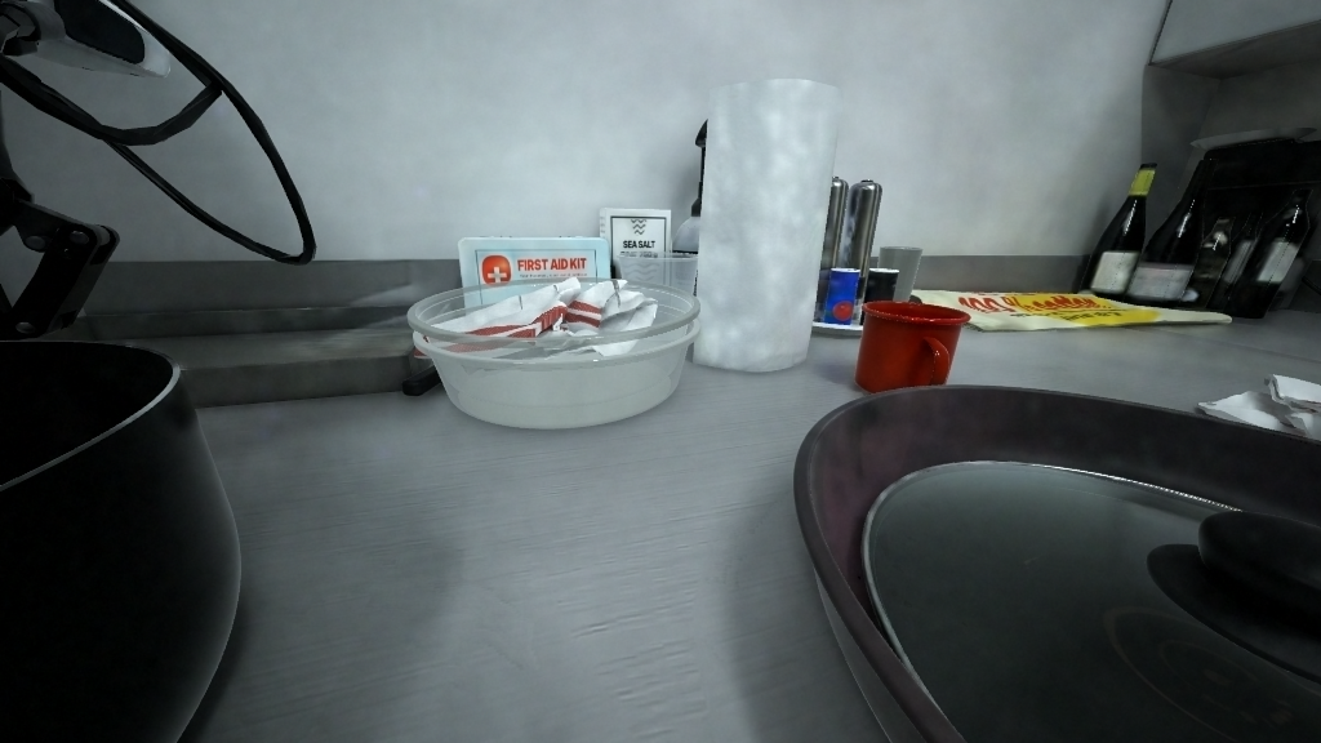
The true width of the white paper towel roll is 13.4 centimetres.
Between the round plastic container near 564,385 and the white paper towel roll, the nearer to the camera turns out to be the round plastic container.
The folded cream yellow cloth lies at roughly 78.9 centimetres from the camera.
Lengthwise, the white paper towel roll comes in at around 27.5 centimetres.
